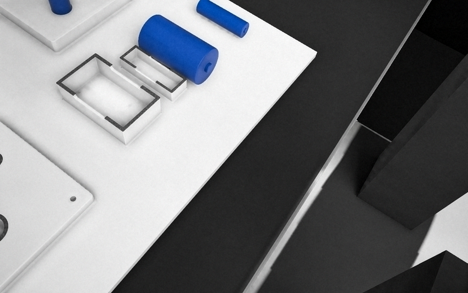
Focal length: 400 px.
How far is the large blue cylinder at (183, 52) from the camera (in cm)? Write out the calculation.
Physical span ≈ 6.5 cm
Opposite edges: (142, 27), (213, 70)
Span in the image = sqrt((213 - 142)^2 + (70 - 27)^2) = 83 px
Depth = focal length * physical span / span in the image = 400 * 6.5 / 83 = 31.3 cm
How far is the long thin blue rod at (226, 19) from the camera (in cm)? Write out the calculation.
Physical span ≈ 5.2 cm
Opposite edges: (197, 3), (247, 31)
Span in the image = sqrt((247 - 197)^2 + (31 - 3)^2) = 57 px
Depth = focal length * physical span / span in the image = 400 * 5.2 / 57 = 36.5 cm
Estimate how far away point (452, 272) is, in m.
0.285
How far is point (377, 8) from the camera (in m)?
0.421
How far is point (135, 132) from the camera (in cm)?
29.6
